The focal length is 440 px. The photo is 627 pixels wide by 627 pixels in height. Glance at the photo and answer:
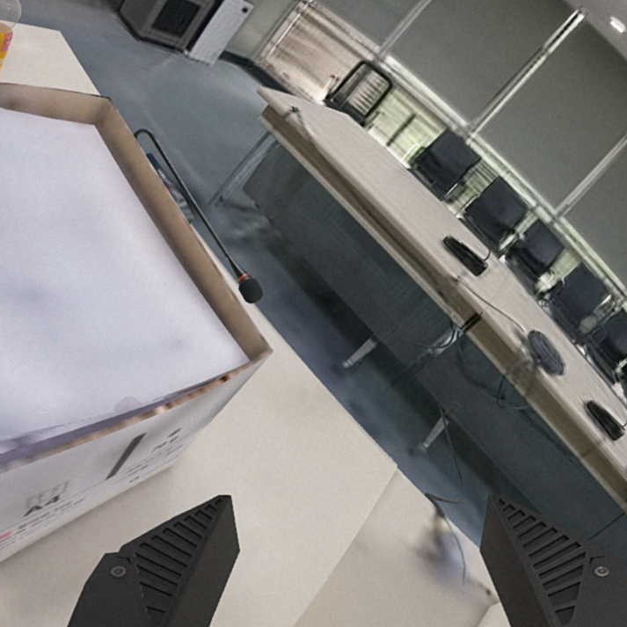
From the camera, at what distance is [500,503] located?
0.434 feet

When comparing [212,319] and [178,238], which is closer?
[212,319]

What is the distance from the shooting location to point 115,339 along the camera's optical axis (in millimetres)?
253

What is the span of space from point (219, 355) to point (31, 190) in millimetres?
185

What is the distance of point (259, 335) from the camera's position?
1.045 ft

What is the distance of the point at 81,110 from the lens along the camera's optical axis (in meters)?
0.379

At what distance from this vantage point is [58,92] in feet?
1.118

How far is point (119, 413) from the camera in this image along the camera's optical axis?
22.3 centimetres

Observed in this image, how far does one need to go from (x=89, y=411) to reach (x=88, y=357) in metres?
0.036

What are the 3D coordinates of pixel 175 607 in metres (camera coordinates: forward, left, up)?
(0.092, 0.037, -0.076)

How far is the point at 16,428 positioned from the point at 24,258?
113mm

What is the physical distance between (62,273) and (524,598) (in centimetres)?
28.4

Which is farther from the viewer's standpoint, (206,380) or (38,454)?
(206,380)

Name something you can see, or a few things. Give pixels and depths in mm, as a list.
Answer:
- bottle [3, 18]: 458 mm

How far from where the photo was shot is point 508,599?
106 millimetres

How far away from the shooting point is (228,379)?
0.272 m

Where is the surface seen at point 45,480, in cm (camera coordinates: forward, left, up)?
(19.0, 14.2, -9.1)

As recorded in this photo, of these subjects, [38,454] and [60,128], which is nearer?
[38,454]
